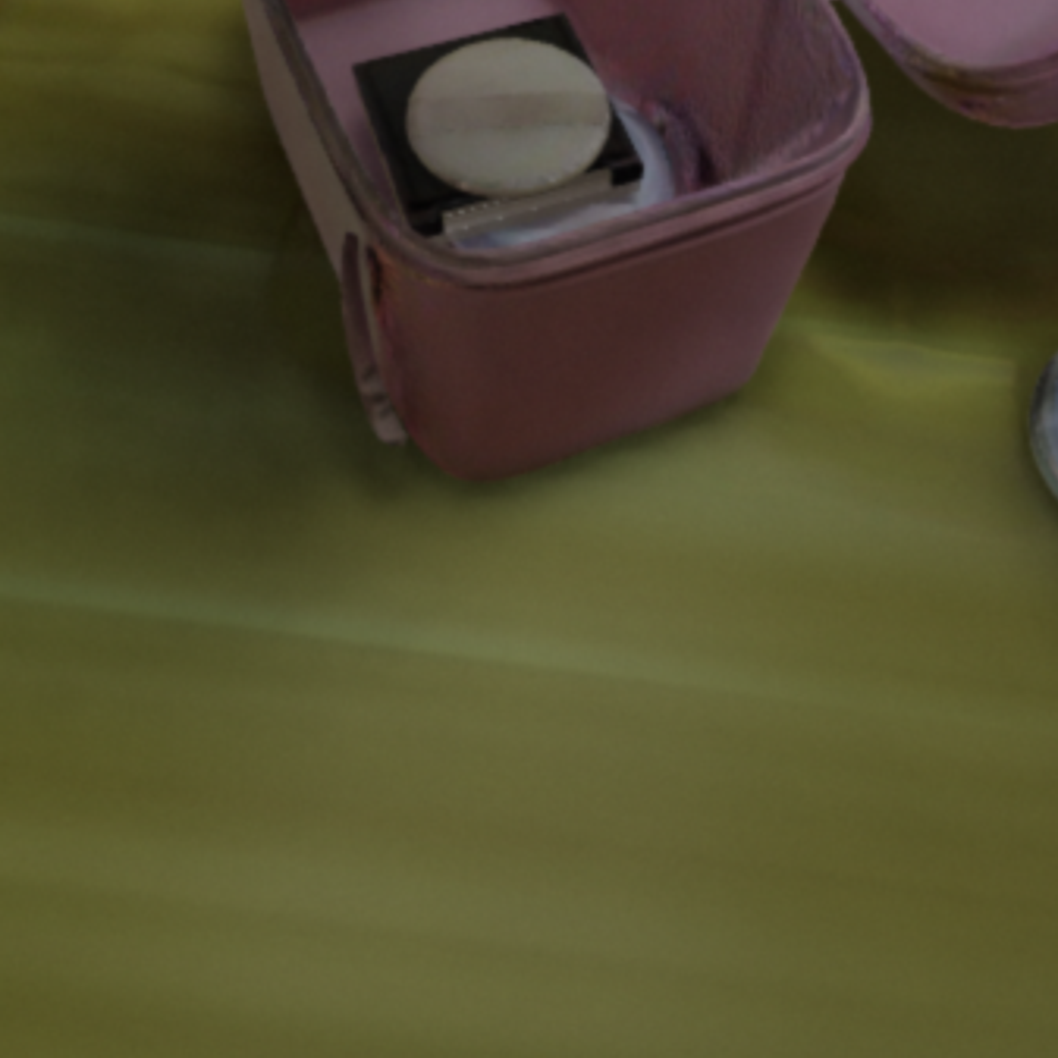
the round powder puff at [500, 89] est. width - 2.2 inches
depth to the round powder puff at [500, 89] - 11.6 inches
